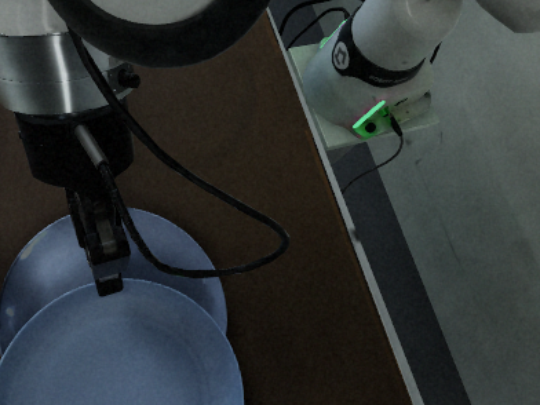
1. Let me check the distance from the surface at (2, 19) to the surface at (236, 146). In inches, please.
approx. 14.4 inches
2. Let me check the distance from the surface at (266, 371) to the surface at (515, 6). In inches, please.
approx. 17.2 inches
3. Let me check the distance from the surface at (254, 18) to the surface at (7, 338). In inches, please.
approx. 15.8 inches
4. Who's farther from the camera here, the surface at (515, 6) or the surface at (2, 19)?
the surface at (515, 6)
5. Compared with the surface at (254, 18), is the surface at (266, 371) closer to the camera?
no
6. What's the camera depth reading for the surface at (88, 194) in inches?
approx. 12.2 inches
